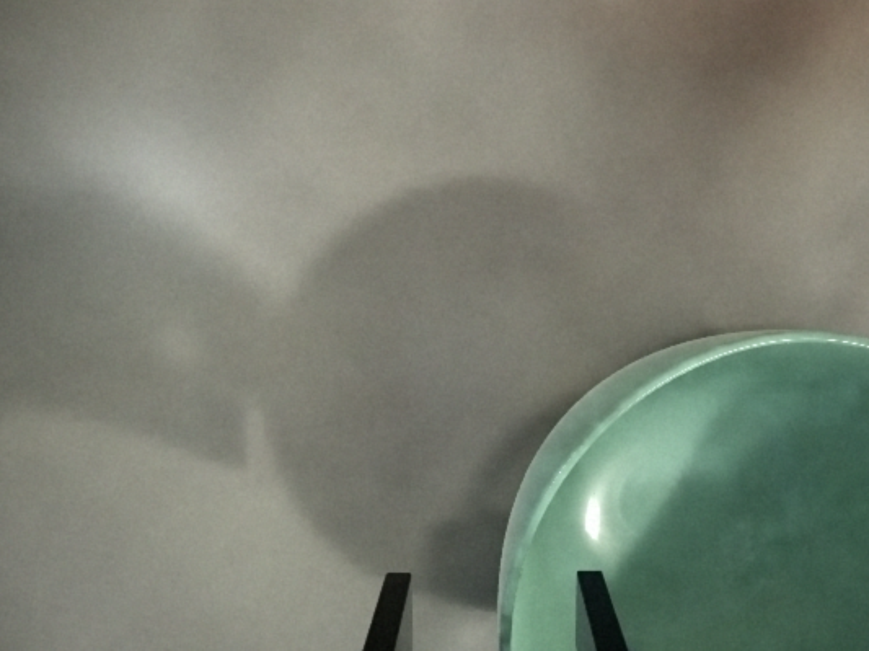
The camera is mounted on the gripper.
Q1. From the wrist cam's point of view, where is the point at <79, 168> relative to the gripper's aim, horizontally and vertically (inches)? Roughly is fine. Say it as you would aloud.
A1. five inches to the left / five inches up

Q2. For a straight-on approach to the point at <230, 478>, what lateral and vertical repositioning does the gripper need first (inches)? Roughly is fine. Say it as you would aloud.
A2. four inches to the left / one inch up

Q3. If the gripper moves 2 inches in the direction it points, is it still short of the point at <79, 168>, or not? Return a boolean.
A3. false

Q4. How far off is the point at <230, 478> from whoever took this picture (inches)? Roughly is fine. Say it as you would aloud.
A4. eight inches

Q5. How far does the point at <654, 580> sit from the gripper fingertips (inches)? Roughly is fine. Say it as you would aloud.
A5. four inches

